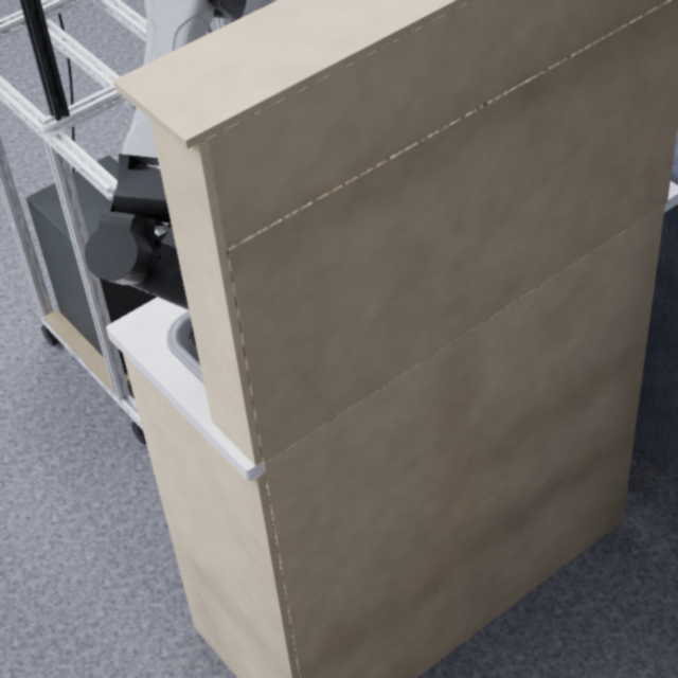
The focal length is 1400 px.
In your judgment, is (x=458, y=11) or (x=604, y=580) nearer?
(x=458, y=11)

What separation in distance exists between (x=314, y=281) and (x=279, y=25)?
0.24 m

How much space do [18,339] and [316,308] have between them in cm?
127.2

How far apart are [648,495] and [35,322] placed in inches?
44.30

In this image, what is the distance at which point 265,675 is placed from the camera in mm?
1862

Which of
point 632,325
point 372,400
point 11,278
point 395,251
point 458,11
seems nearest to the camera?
point 458,11

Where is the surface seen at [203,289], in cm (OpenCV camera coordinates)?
(-12.6, -4.6, 130.9)

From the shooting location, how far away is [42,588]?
213.4 cm

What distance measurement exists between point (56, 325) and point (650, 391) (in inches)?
39.42

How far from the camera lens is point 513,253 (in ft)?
5.03

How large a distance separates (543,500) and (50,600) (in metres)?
0.76

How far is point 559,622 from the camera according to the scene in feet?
6.67

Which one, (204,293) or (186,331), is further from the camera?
(186,331)

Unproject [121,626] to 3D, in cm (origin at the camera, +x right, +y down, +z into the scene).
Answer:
(-32.3, 42.7, 207.7)

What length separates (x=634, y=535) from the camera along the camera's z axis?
2128 millimetres

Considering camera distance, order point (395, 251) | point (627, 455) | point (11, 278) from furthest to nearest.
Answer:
point (11, 278) > point (627, 455) > point (395, 251)

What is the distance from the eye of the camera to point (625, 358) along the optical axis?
72.69 inches

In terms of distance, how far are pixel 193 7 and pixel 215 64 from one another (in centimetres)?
30.3

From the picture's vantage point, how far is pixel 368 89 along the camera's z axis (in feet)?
4.07

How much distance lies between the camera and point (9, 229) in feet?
8.92

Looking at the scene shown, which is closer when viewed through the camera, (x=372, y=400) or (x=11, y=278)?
(x=372, y=400)

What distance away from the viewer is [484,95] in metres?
1.35

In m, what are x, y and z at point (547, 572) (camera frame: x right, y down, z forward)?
(0.308, 0.346, 2.072)
